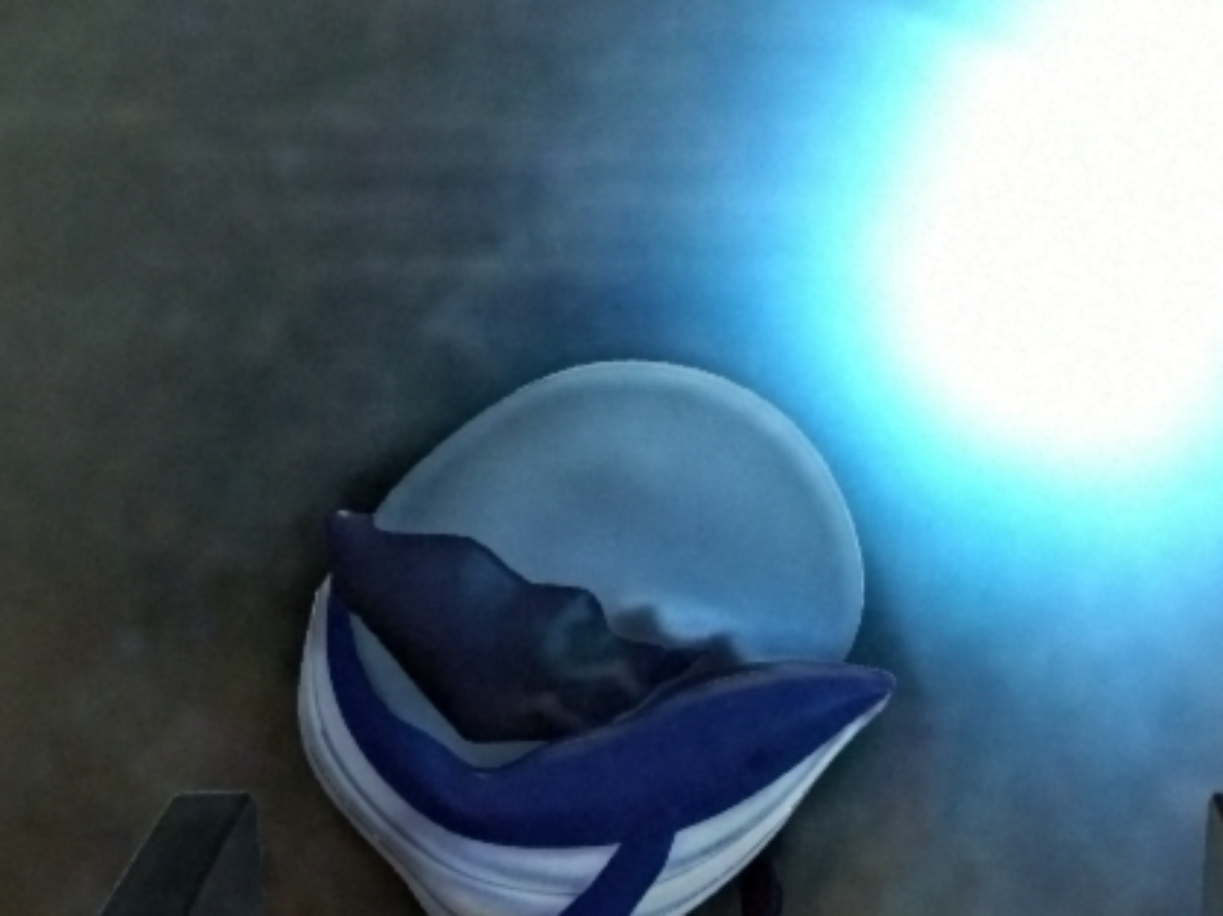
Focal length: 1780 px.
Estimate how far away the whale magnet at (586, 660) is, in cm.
20.7
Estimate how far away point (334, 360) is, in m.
0.209
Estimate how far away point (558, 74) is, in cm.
20.7
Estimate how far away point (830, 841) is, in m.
0.219
